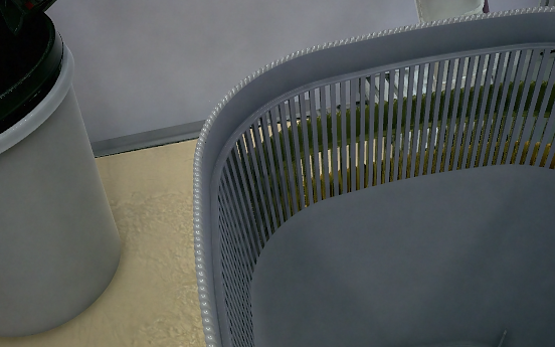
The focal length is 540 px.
In camera coordinates, the grey container at <443, 259> has a depth of 0.390 metres.
The distance between the lens and the grey bin at <15, 269> is 0.519 metres.
In this image, the depth of the spot at pixel <214, 339> is roughly 0.157 metres.
Between the spot at pixel <549, 282> and the spot at pixel <273, 189>, the one that lies farther from the camera is the spot at pixel <549, 282>.
The distance from the camera to the spot at pixel <103, 10> is 0.744 metres.
